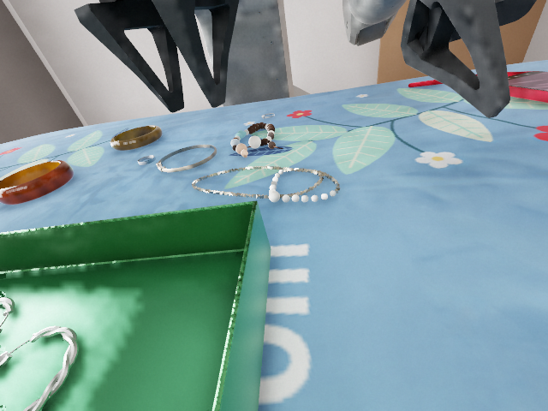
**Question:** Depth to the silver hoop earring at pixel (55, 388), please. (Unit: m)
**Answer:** It's roughly 0.09 m from the lens.

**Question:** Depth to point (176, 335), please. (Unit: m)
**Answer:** It's roughly 0.10 m from the lens.

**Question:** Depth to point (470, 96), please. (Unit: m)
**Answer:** It's roughly 0.13 m from the lens.

